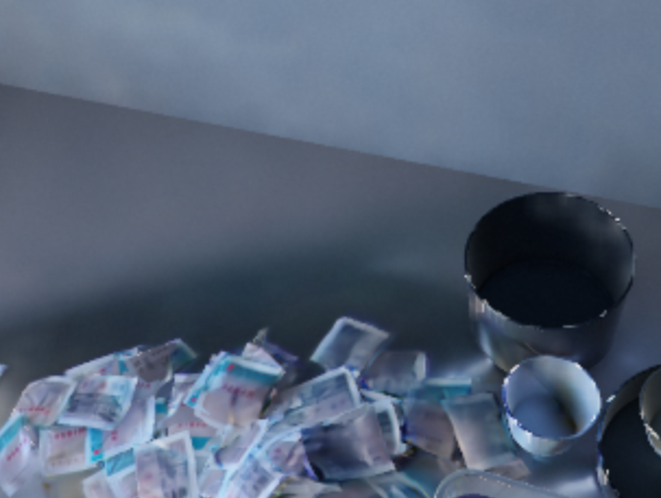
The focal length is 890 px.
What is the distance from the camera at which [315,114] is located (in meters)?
1.441

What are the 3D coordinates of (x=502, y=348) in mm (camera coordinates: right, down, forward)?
(221, 128, 1155)

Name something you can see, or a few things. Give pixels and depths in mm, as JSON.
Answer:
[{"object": "dark metallic canister", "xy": [546, 304], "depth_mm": 1255}, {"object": "packet", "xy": [350, 453], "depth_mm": 1116}]

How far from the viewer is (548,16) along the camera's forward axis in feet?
3.662

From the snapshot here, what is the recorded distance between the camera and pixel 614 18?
1.084 meters

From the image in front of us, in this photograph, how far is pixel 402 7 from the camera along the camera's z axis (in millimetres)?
1190

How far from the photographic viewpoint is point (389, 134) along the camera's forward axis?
1.413 m

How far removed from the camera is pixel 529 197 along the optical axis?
46.63 inches

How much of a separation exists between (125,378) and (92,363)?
0.071 metres

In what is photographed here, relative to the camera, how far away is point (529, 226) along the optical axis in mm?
1234

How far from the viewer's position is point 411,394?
1198 mm

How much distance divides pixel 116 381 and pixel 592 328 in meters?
0.658

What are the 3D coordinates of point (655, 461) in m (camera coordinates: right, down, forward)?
(0.400, 0.263, 1.107)
